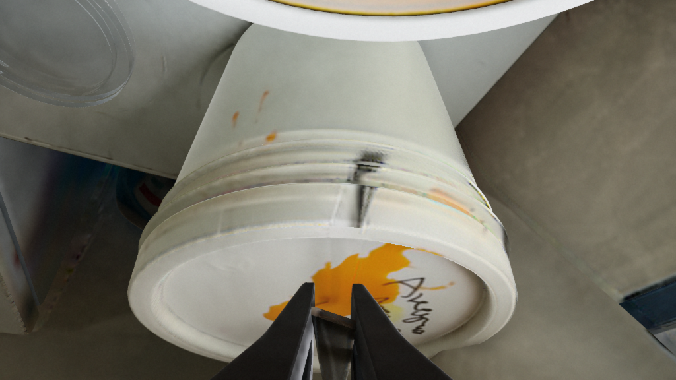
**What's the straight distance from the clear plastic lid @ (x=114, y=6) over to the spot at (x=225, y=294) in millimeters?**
213 mm

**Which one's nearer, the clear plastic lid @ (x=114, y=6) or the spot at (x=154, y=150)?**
the clear plastic lid @ (x=114, y=6)

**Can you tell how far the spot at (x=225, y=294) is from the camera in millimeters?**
217 mm

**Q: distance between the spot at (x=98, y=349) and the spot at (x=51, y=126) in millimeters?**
671 mm

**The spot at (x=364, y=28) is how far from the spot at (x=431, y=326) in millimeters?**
207 mm

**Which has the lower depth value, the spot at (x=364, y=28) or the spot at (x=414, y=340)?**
the spot at (x=364, y=28)

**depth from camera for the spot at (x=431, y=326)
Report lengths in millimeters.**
254 mm

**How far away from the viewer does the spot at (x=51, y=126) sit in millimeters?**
376 mm

